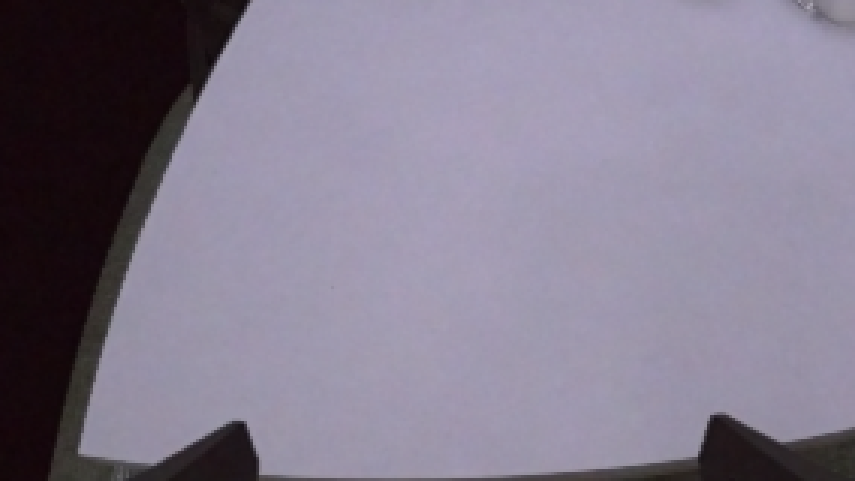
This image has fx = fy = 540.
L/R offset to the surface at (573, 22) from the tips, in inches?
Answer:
right: 2.8
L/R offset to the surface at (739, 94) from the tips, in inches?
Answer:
right: 6.5
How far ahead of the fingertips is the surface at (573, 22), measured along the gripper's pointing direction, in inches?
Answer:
12.5
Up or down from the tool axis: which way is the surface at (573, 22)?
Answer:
up
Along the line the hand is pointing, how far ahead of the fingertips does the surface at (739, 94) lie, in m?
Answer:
0.233
